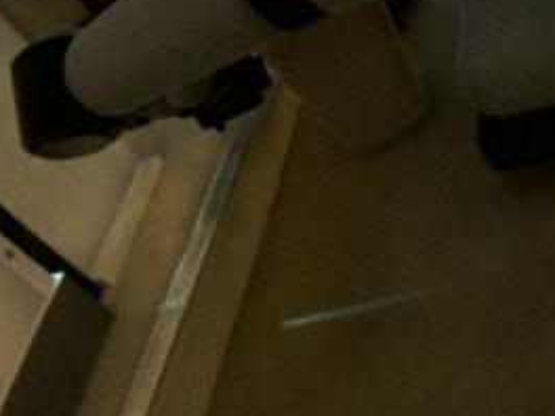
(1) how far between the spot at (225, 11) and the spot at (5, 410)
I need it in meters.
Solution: 0.538 m
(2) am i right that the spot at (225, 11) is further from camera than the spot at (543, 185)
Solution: No
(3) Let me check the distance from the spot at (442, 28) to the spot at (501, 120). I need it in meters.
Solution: 0.413 m
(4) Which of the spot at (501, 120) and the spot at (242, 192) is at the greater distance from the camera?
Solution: The spot at (242, 192)
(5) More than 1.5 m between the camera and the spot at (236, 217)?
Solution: No
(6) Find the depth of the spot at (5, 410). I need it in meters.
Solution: 0.543 m
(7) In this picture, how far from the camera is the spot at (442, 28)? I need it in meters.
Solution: 0.863 m
